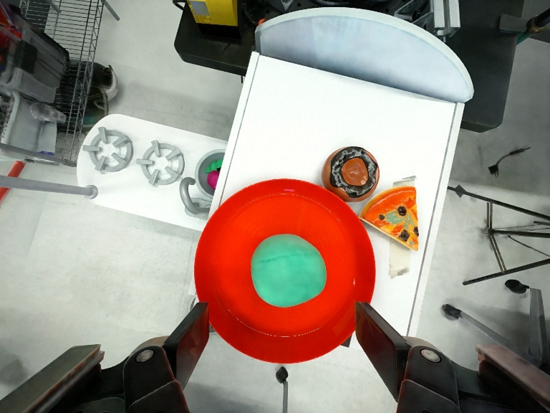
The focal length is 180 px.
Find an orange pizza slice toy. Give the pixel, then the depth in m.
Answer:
(394, 212), 0.193 m

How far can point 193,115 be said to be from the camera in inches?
41.26

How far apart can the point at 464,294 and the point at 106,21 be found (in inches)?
100.76

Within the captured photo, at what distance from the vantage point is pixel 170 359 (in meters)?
0.070

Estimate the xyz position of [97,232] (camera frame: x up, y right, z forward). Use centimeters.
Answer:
(-14.5, -98.7, 101.8)

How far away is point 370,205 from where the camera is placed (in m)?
0.195

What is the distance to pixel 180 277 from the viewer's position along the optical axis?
3.314ft

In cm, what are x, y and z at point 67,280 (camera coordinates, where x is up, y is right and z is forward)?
(-40.6, -113.7, 100.6)

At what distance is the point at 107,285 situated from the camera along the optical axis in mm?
1006

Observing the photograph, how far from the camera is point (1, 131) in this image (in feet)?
2.449

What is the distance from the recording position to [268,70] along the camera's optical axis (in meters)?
0.215

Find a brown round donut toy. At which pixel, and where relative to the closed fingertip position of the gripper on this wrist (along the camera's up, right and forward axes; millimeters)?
(356, 168), offset (106, 80, 69)

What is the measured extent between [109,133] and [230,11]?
0.547m

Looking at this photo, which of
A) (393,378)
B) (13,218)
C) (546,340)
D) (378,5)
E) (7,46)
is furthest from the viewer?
(13,218)

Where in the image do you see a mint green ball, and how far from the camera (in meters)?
(304,274), 0.140 meters

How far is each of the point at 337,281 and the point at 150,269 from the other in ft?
3.731

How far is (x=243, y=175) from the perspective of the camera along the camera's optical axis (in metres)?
0.209

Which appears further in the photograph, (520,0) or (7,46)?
(7,46)

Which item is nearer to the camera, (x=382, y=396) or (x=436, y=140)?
(x=436, y=140)

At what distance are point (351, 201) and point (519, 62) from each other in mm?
1812
